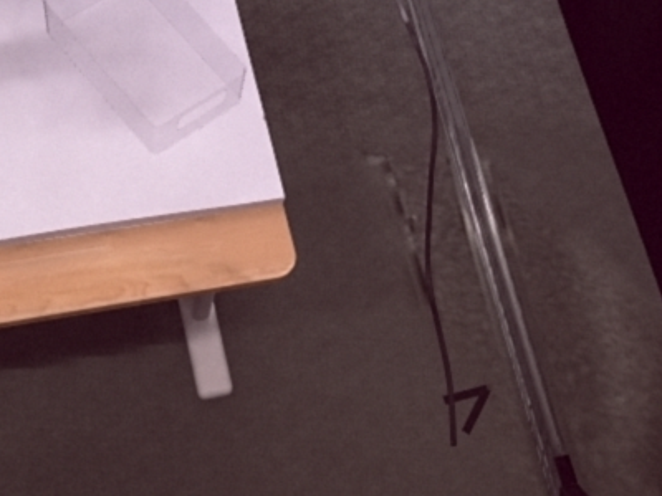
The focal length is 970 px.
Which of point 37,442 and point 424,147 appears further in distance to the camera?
point 424,147

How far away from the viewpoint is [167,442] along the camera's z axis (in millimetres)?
1729

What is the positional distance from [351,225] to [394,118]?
285mm

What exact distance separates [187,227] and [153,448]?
2.016 ft

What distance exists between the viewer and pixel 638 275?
2058mm

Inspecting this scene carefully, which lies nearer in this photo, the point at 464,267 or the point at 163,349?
the point at 163,349

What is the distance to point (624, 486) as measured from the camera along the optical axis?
6.100ft

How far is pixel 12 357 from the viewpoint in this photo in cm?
173.7

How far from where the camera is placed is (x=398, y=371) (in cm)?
186.9

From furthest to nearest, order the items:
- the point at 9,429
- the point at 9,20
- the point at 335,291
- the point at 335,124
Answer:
the point at 335,124
the point at 335,291
the point at 9,429
the point at 9,20

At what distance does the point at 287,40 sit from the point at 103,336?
31.06 inches

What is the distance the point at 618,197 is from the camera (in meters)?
2.131

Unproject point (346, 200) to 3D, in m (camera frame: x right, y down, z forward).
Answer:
(0.032, -0.097, 2.002)

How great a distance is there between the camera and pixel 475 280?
198.2 centimetres

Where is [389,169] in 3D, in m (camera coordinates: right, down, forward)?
(0.123, -0.166, 2.053)

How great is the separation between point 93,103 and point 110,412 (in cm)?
66.7

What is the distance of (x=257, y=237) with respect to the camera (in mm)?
1270
